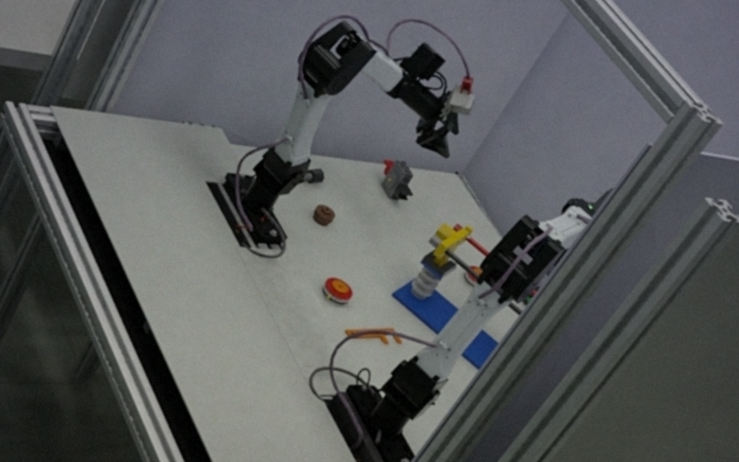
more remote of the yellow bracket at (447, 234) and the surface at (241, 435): yellow bracket at (447, 234)
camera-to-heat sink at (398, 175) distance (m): 3.29
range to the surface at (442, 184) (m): 3.50
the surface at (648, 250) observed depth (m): 1.98
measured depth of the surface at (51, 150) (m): 2.89
